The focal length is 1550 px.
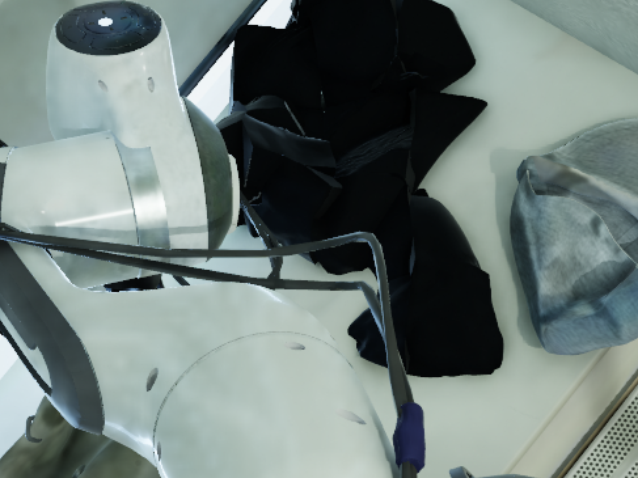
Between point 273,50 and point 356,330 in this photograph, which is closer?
point 356,330

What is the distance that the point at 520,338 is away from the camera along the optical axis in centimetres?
125.3

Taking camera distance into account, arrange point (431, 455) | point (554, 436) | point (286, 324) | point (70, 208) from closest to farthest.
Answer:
point (286, 324), point (70, 208), point (431, 455), point (554, 436)

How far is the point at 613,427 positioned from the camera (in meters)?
1.38

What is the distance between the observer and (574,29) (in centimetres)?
135.8

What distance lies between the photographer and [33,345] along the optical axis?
0.83 metres

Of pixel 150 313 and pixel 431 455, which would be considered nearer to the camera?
pixel 150 313

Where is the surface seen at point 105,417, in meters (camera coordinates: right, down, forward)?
(-0.111, 0.092, 0.802)

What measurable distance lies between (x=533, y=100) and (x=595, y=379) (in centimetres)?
24.6

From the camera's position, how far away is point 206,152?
38.06 inches

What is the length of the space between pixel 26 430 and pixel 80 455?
0.221 ft

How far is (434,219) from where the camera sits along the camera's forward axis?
128.6cm

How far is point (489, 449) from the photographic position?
1.22 metres

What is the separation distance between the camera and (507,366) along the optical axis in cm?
124.5

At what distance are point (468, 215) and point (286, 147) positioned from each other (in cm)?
16.5

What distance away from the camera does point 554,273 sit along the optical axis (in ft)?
4.04

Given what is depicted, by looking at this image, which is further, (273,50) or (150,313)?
(273,50)

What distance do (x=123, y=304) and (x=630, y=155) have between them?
0.61 metres

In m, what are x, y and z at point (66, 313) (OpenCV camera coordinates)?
(-0.134, 0.040, 0.821)

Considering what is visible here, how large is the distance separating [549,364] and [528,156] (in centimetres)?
17.1

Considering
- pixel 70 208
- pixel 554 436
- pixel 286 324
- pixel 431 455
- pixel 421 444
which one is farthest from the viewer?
pixel 554 436

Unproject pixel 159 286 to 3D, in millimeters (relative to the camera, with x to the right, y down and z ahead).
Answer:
(-119, 35, 1155)
